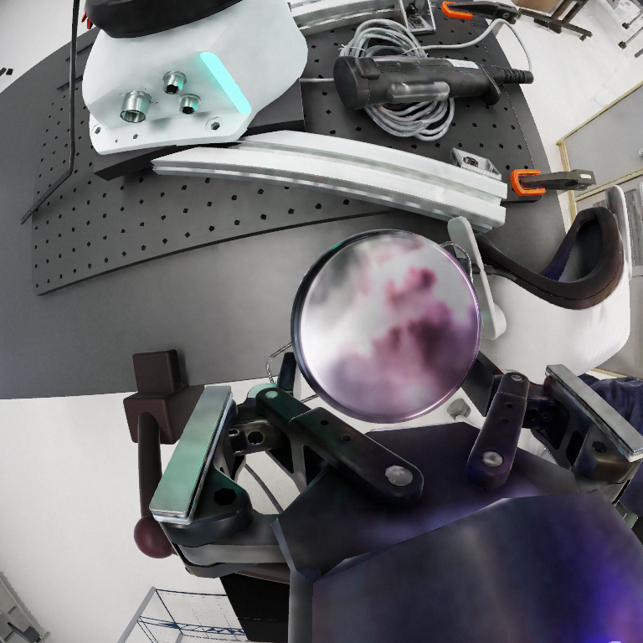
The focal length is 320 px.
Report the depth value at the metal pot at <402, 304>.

The metal pot at <402, 304> sits about 129 millimetres away.

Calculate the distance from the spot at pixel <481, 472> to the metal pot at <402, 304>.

Around 77 millimetres.

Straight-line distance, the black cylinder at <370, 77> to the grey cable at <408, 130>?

It's about 66 millimetres.

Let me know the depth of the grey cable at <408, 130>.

Close to 256 millimetres.

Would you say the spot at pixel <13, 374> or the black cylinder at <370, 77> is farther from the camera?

The spot at pixel <13, 374> sits farther back.

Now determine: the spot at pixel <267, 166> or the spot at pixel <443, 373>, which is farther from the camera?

The spot at pixel <267, 166>, I'd say.

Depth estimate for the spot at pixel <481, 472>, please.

Around 66 millimetres.

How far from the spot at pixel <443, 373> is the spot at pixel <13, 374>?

Best guess: 533 millimetres.

